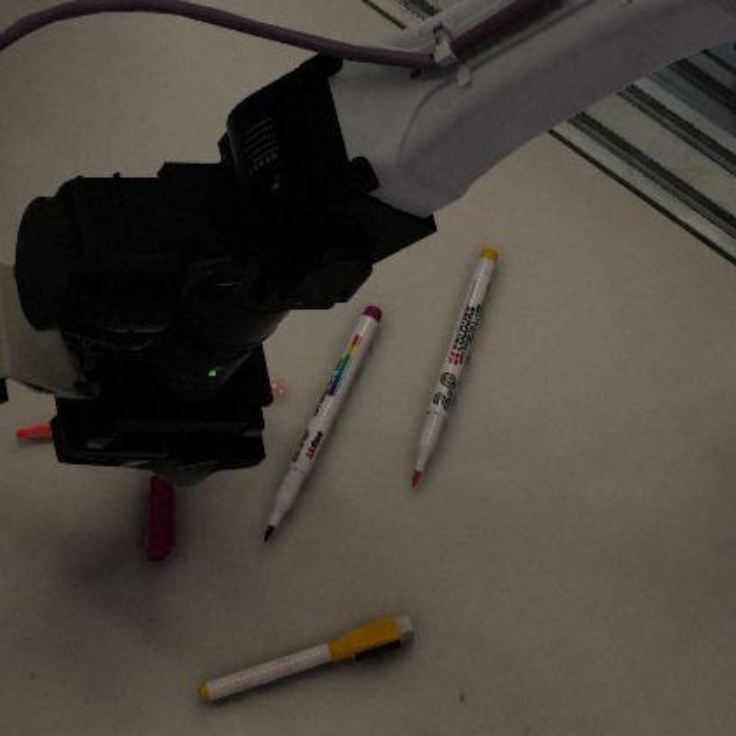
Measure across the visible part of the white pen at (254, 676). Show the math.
True size: about 6.6 cm
Endpoints: (200, 694), (330, 651)
Size in pixels = sqrt((330 - 200)^2 + (694 - 651)^2) = 137 px
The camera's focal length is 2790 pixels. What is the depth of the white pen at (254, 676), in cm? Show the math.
Depth = focal length * true size / size in pixels = 2790 * 6.6 / 137 = 134.4 cm
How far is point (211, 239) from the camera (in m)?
1.151
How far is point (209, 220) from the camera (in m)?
1.155
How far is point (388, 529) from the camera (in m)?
1.388
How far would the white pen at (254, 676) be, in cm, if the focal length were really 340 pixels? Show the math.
Depth = focal length * true size / size in pixels = 340 * 6.6 / 137 = 16.4 cm
